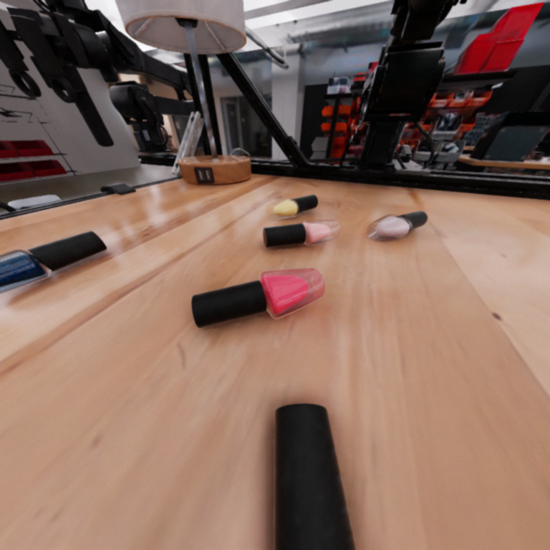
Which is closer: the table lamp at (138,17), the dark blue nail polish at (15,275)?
the dark blue nail polish
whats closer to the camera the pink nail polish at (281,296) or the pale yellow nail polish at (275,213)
the pink nail polish
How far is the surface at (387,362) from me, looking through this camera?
68 mm
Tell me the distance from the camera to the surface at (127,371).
65 mm
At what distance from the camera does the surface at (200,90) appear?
265 mm
